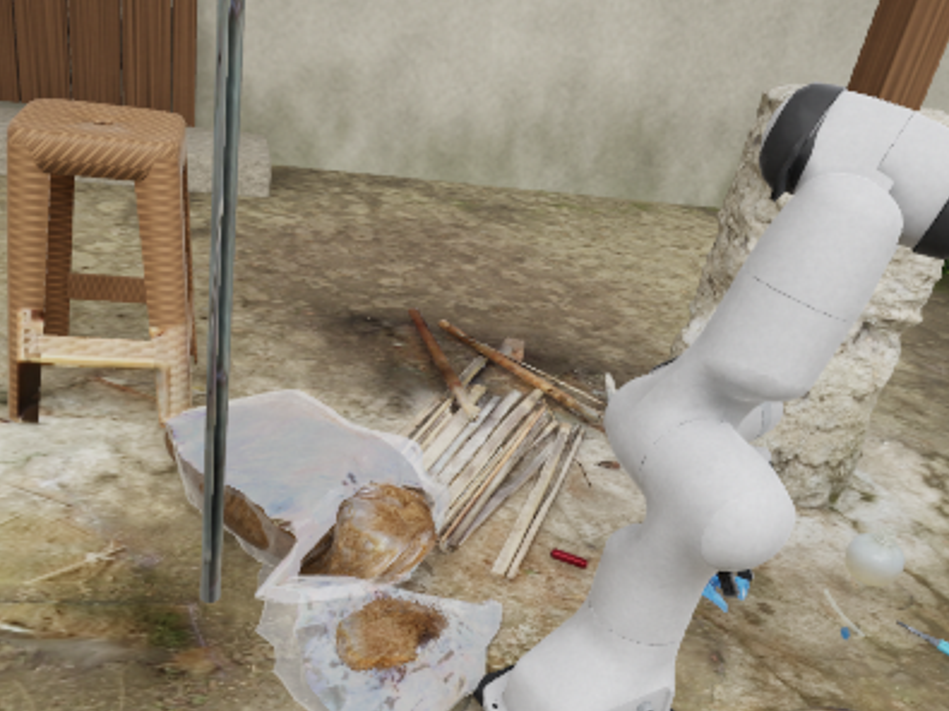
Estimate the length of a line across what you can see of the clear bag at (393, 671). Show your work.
Physical span ≈ 23.8 cm
Edge pixels: (276, 653), (477, 685)
Span in the image = √((477 - 276)² + (685 - 653)²) = 204 px
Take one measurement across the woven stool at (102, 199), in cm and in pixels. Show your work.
Physical span ≈ 41.1 cm
Edge pixels: (102, 103), (102, 367)
Span in the image = 367 - 103 = 264 px
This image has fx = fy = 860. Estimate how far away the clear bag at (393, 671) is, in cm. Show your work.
Depth = focal length · physical span / span in the image = 860 · 23.8 / 204 = 100.3 cm
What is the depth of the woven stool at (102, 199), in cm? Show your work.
Depth = focal length · physical span / span in the image = 860 · 41.1 / 264 = 133.9 cm
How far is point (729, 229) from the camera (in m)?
1.45
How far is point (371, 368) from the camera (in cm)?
170.8
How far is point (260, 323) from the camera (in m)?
1.82
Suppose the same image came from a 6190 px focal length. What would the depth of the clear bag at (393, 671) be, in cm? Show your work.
Depth = focal length · physical span / span in the image = 6190 · 23.8 / 204 = 722.2 cm
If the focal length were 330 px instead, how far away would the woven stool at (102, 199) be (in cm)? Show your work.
Depth = focal length · physical span / span in the image = 330 · 41.1 / 264 = 51.4 cm
